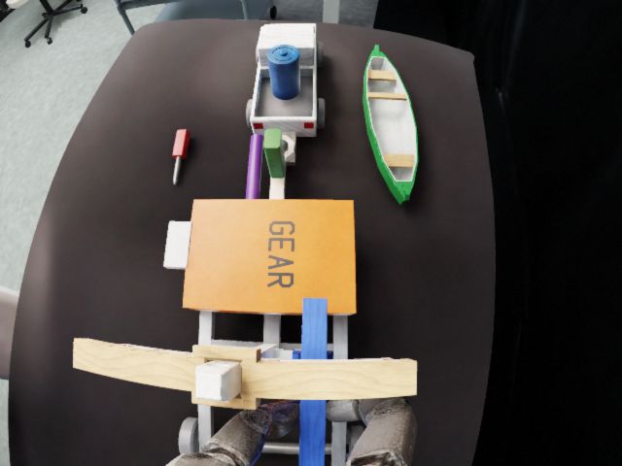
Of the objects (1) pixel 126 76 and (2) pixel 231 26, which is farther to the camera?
(2) pixel 231 26

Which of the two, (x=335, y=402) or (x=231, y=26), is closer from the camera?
(x=335, y=402)

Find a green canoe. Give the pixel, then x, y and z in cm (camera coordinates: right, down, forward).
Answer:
(396,163), at (9.2, -7.5, 33.3)

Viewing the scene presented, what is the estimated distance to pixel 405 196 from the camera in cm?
31.0

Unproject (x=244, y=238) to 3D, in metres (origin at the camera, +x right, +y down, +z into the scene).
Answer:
(-0.053, 0.004, 0.252)

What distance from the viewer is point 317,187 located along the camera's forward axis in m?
0.348

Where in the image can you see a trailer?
(268, 265)

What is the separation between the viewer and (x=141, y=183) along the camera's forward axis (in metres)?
0.350

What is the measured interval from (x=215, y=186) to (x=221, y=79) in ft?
0.560

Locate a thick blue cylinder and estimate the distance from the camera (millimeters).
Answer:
[289,72], 301 millimeters

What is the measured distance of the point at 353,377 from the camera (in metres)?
0.112

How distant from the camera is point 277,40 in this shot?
0.315 metres

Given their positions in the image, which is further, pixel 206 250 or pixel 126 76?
pixel 126 76

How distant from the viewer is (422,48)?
1.393 ft

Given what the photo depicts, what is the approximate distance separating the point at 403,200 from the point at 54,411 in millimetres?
485

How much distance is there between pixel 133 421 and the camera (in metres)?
0.267

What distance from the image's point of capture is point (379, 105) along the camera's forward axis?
14.96 inches

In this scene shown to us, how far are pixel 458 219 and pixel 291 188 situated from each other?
19.3 cm

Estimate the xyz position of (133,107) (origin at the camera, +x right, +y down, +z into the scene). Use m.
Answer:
(-0.255, -0.181, 0.387)

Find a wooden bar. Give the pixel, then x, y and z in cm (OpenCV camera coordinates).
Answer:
[266, 381], at (-1.7, 5.6, 11.1)

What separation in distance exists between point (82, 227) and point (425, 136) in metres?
0.448
